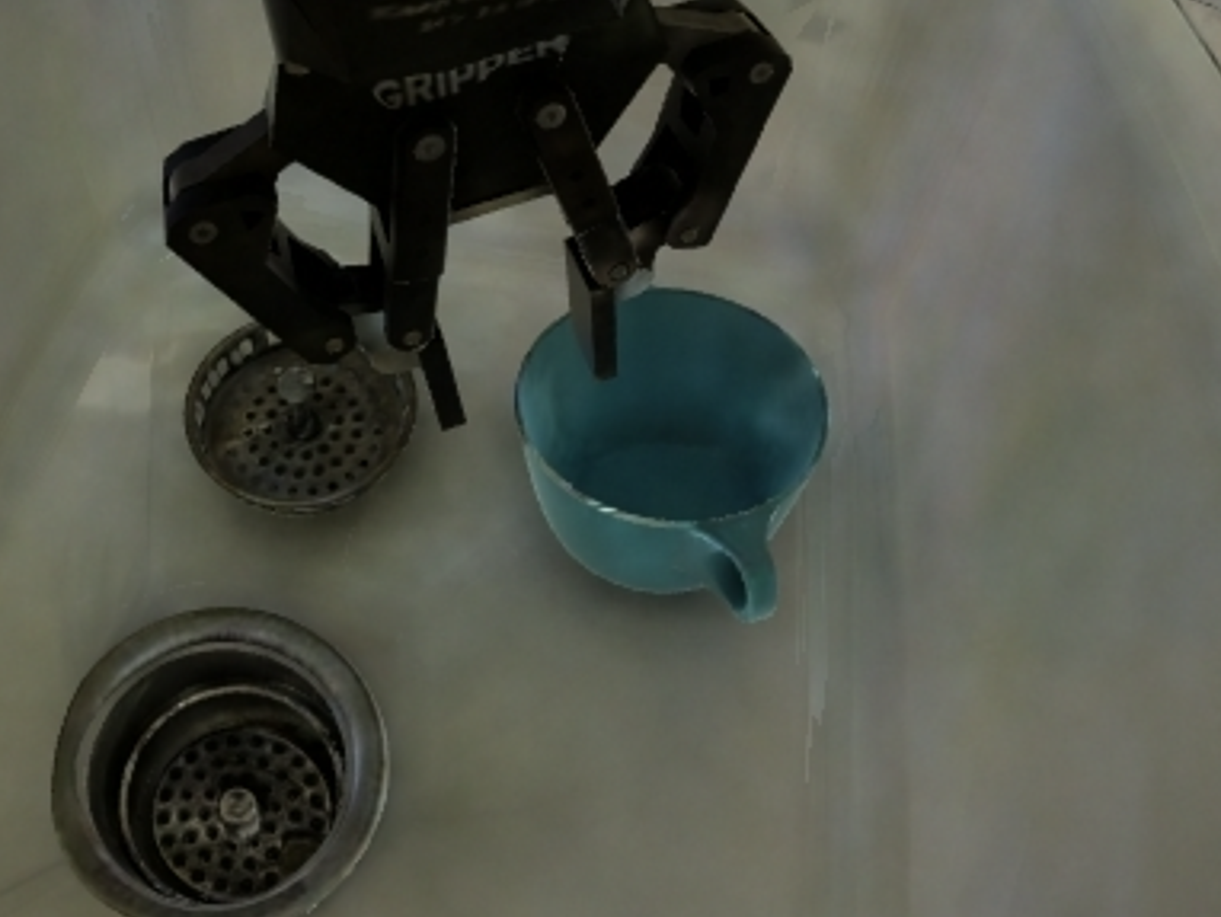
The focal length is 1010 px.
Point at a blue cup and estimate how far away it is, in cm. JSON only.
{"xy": [723, 448], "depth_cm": 37.3}
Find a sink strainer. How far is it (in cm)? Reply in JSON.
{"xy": [286, 426], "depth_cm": 34.0}
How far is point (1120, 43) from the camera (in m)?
0.227
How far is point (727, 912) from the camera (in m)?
0.289
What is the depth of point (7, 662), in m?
0.291
